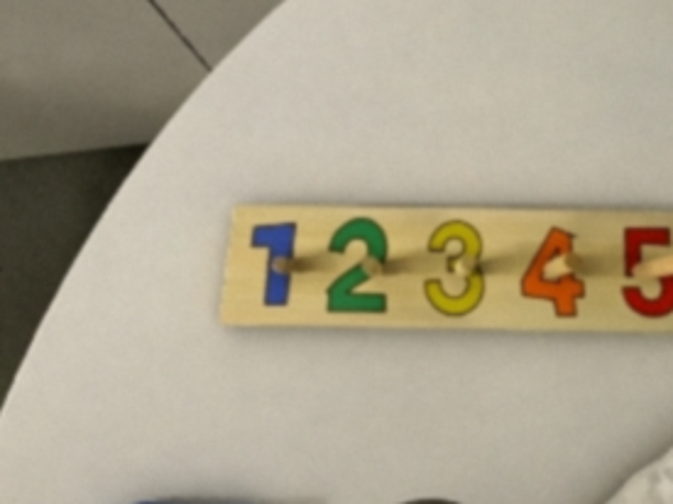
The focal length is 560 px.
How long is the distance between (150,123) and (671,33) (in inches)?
49.19

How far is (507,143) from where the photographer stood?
27.8cm

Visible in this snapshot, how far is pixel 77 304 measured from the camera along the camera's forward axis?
30.4cm

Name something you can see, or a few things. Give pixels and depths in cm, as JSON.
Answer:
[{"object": "wooden peg toy", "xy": [312, 285], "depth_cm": 27.3}]

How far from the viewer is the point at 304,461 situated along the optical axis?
279 mm

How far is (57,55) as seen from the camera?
1002 mm

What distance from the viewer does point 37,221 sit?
1.498 m

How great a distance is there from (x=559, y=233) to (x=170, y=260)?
18.9 centimetres

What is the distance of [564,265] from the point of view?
0.219 metres

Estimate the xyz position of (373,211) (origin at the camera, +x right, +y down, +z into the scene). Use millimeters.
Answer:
(20, -22, 272)

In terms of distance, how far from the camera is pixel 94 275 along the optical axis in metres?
0.305

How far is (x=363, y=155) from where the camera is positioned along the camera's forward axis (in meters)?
0.290

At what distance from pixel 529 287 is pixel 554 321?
0.059 feet

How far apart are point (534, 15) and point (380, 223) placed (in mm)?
147

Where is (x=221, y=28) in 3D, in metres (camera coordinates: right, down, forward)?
(-0.190, -0.386, 0.930)
